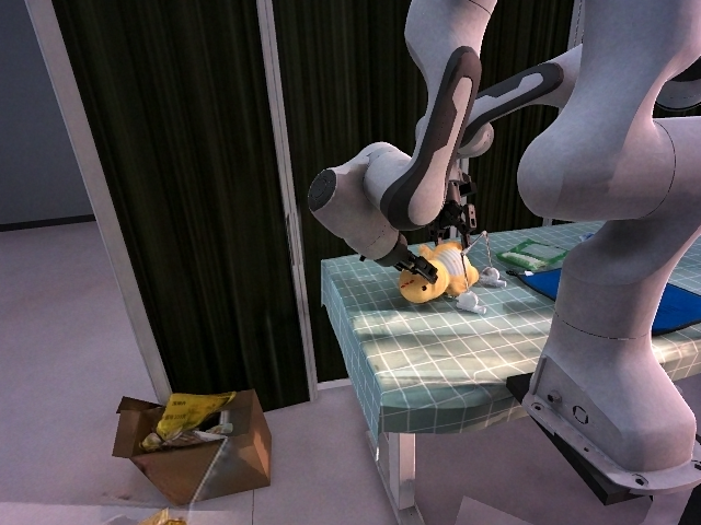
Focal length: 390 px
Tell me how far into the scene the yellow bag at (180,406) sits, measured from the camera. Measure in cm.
I'd estimate 130.9 cm.
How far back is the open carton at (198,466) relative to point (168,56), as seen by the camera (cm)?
Just about 18.0 cm.
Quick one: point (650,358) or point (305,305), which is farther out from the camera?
Point (305,305) is further away.
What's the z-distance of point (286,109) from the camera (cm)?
Estimated at 119.9 cm.
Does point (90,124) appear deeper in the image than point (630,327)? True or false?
true
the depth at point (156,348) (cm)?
Estimated at 132.9 cm.
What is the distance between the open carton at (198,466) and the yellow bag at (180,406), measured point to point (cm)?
Looks like 20.3 cm.
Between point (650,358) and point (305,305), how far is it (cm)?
111.5 cm or so.
